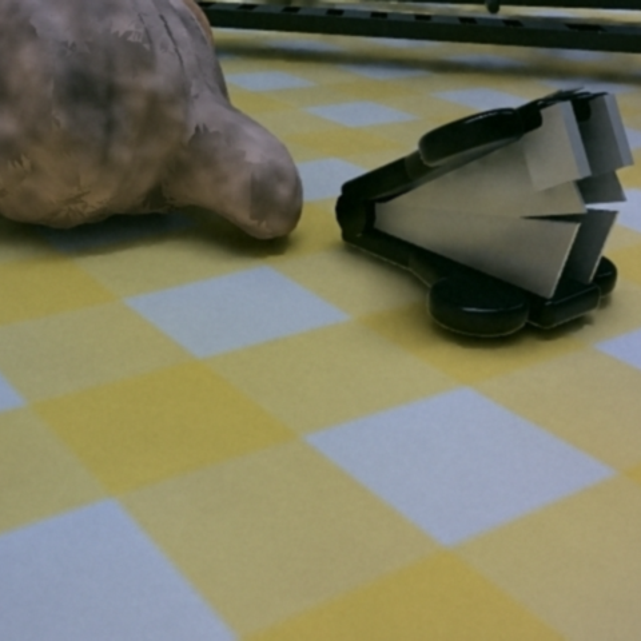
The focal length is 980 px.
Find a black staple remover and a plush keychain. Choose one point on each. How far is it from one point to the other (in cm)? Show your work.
Black staple remover: pixel (516, 210), depth ≈ 16.4 cm
Plush keychain: pixel (118, 94), depth ≈ 18.3 cm
Offset across the image ≈ 7.4 cm
Depth offset = 18.3 - 16.4 = 1.9 cm
Distance = √(offset across the image² + depth offset²) = √(7.4² + 1.9²) = 7.6 cm
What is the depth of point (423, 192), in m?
0.18
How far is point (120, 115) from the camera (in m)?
0.18
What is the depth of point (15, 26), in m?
0.18
